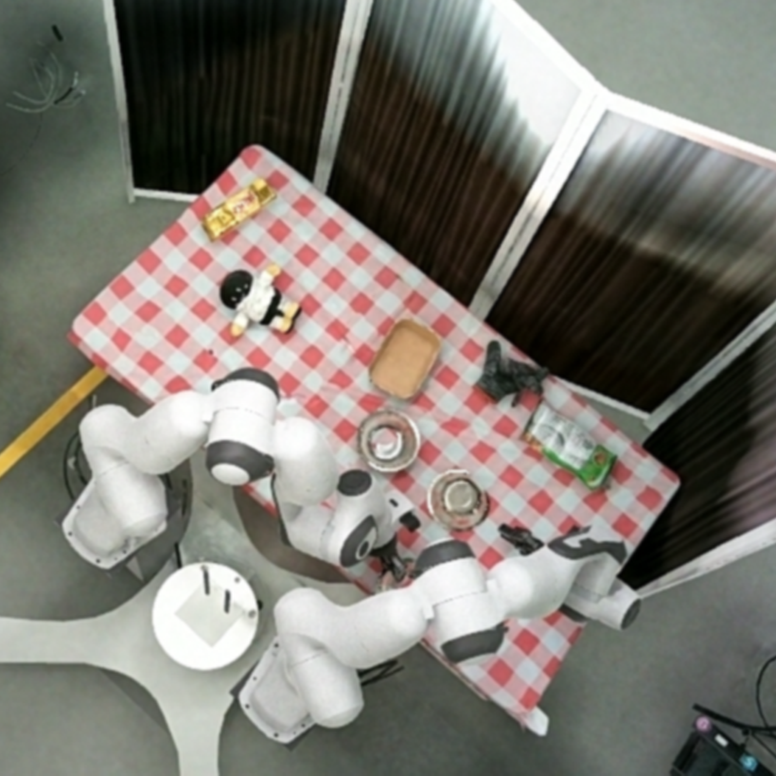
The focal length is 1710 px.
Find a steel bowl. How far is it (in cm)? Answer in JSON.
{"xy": [398, 454], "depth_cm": 359.3}
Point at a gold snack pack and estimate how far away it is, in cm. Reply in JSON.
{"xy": [246, 207], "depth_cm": 368.8}
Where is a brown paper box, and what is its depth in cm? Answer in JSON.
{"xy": [394, 374], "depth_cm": 363.8}
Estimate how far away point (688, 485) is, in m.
3.629
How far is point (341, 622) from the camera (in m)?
3.000
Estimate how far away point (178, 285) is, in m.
3.677
